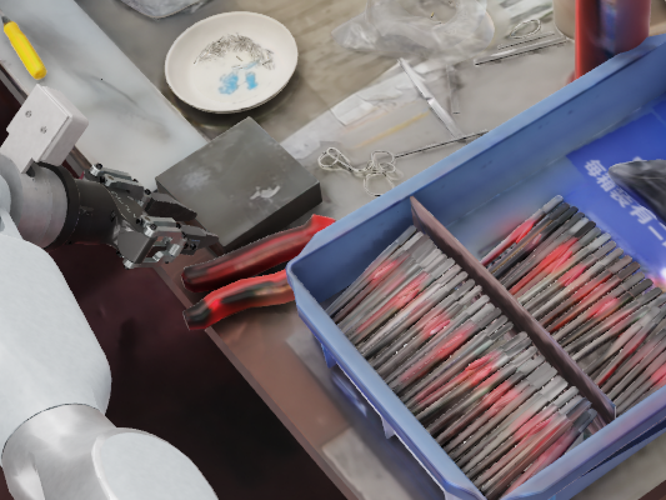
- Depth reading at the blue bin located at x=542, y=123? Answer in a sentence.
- The estimated depth of the blue bin located at x=542, y=123 from the camera is 1.58 meters.
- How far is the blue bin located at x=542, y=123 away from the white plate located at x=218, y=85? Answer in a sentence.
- The vector from the blue bin located at x=542, y=123 to the white plate located at x=218, y=85 has a length of 0.32 meters.
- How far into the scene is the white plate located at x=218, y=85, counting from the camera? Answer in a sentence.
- Looking through the camera, the white plate located at x=218, y=85 is about 1.72 meters away.
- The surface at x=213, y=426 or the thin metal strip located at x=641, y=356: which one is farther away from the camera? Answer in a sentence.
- Between the surface at x=213, y=426 and the thin metal strip located at x=641, y=356, the more distant from the lens is the surface at x=213, y=426.
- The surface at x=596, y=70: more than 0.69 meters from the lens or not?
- yes
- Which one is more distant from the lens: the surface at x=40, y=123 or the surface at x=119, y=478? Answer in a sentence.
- As for the surface at x=40, y=123 and the surface at x=119, y=478, the farther away is the surface at x=40, y=123.
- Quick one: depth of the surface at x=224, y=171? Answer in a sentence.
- The surface at x=224, y=171 sits 1.63 meters from the camera.
